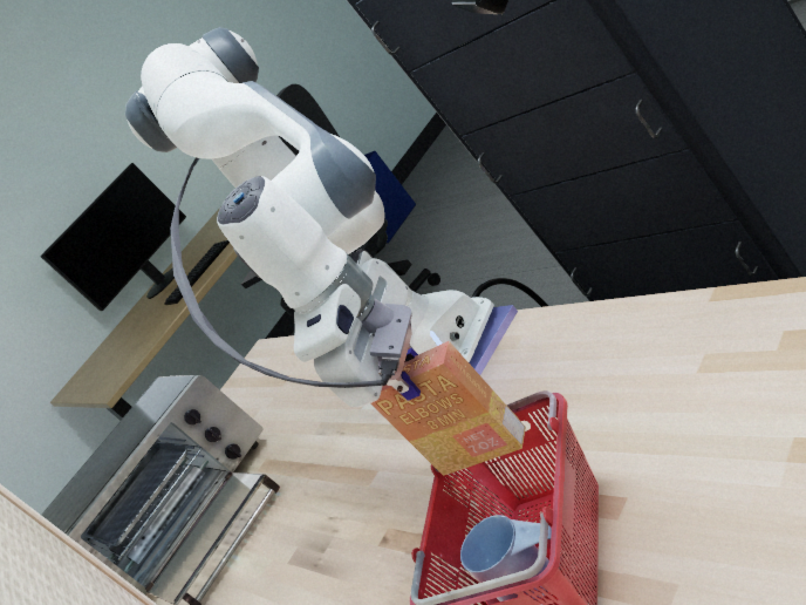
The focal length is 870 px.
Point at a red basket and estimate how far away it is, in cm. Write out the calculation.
Pixel: (439, 516)
Opposite edges: (429, 497), (598, 497)
Apparent size = 598 - 429 = 169 px
Real size ≈ 21.4 cm
Depth = focal length · real size / apparent size = 870 · 21.4 / 169 = 110.2 cm
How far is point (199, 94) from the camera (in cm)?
112.0
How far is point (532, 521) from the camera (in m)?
1.173
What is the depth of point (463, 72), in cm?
153.9
